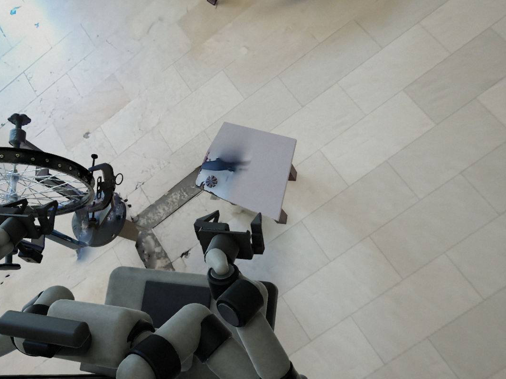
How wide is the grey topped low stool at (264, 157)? I'd say 0.25 m.
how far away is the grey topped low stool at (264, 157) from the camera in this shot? Approximately 1.47 m.
